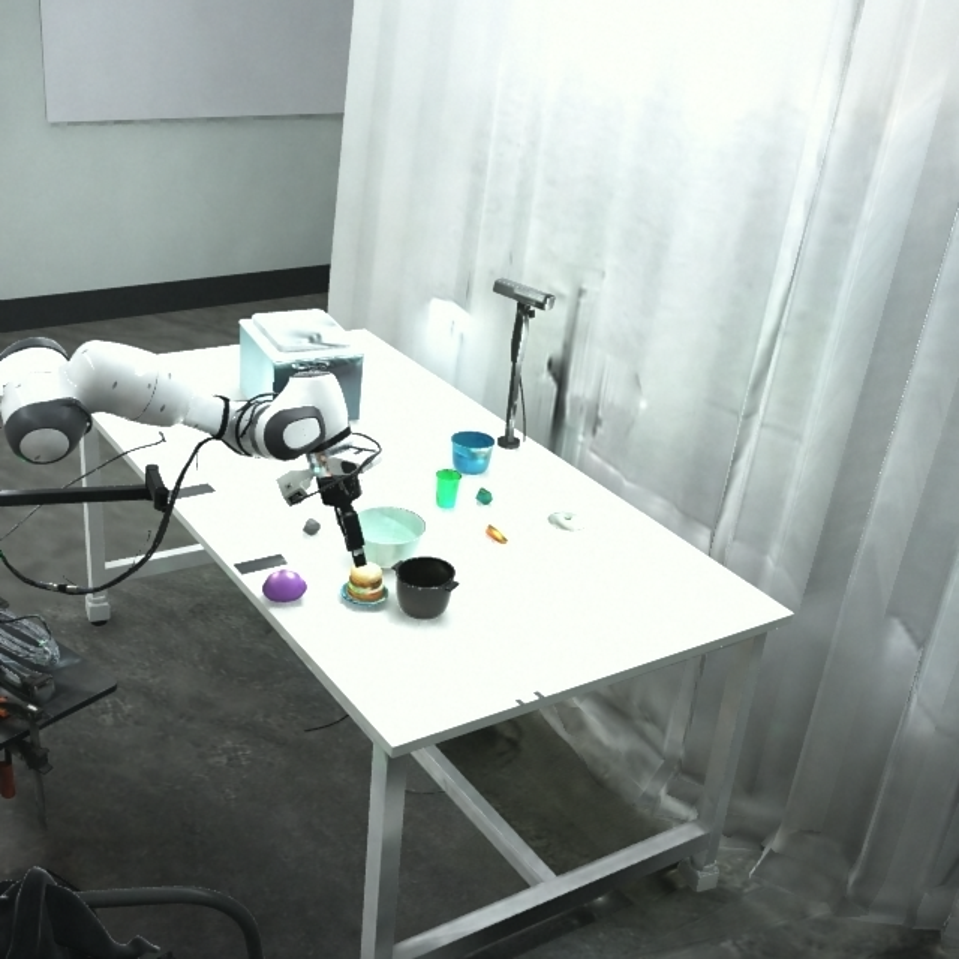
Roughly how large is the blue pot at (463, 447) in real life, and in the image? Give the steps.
Physical size ≈ 10.0 cm
Edge pixels: (451, 452), (492, 452)
Size in pixels = 492 - 451 = 41 px
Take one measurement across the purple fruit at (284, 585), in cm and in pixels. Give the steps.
Physical size ≈ 8.5 cm
Edge pixels: (262, 585), (307, 585)
Size in pixels = 307 - 262 = 45 px
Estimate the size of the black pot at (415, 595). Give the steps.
Physical size ≈ 12.3 cm
Edge pixels: (395, 592), (458, 581)
Size in pixels = √((458 - 395)² + (592 - 581)²) = 64 px
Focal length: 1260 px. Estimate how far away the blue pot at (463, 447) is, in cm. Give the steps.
Depth = focal length × physical size / size in pixels = 1260 × 10.0 / 41 = 307.3 cm
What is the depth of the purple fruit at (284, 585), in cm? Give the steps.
Depth = focal length × physical size / size in pixels = 1260 × 8.5 / 45 = 238.0 cm
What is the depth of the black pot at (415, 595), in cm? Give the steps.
Depth = focal length × physical size / size in pixels = 1260 × 12.3 / 64 = 242.2 cm
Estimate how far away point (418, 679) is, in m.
2.254
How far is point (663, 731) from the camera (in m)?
3.189
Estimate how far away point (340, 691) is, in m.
2.206
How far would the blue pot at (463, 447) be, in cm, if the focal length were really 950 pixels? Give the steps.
Depth = focal length × physical size / size in pixels = 950 × 10.0 / 41 = 231.7 cm
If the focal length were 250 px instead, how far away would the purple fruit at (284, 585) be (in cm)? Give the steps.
Depth = focal length × physical size / size in pixels = 250 × 8.5 / 45 = 47.2 cm
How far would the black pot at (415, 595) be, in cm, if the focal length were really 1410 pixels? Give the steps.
Depth = focal length × physical size / size in pixels = 1410 × 12.3 / 64 = 271.0 cm
